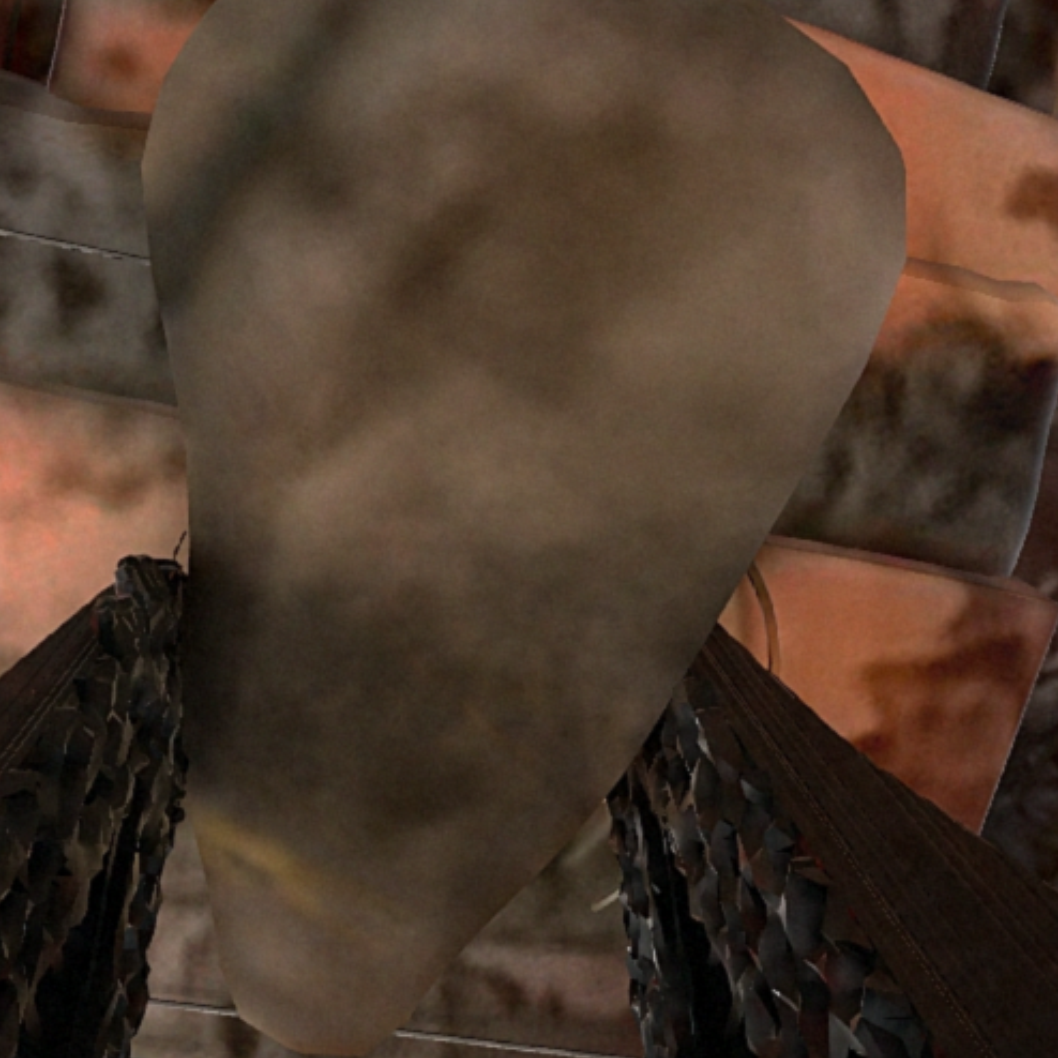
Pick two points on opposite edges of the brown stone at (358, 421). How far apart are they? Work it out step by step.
True size ≈ 4.9 cm
Edges: (158, 302), (711, 631)
Size in pixels = √((711 - 158)² + (631 - 302)²) = 643 px
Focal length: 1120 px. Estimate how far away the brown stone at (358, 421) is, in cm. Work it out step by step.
Depth = focal length · true size / size in pixels = 1120 · 4.9 / 643 = 8.5 cm
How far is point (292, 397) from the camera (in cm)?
8.4
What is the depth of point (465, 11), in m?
0.08
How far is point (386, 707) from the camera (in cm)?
8.9
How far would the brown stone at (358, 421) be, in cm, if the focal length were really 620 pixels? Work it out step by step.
Depth = focal length · true size / size in pixels = 620 · 4.9 / 643 = 4.7 cm
